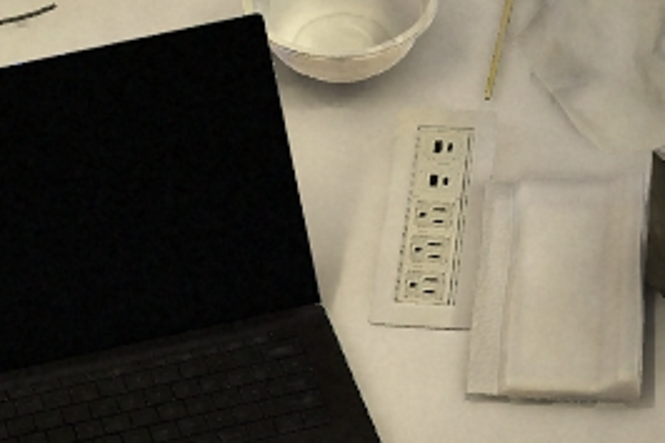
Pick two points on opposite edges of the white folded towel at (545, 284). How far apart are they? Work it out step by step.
Real size ≈ 12.2 cm
Edge pixels: (478, 282), (642, 287)
Apparent size = √((642 - 478)² + (287 - 282)²) = 164 px
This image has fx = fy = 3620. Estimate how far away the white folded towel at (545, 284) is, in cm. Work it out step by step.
Distance = focal length × real size / apparent size = 3620 × 12.2 / 164 = 269.3 cm
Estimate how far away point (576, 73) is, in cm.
284.6
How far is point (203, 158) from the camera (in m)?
2.646
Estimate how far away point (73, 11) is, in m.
2.965
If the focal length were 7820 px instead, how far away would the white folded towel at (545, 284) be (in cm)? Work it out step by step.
Distance = focal length × real size / apparent size = 7820 × 12.2 / 164 = 581.7 cm
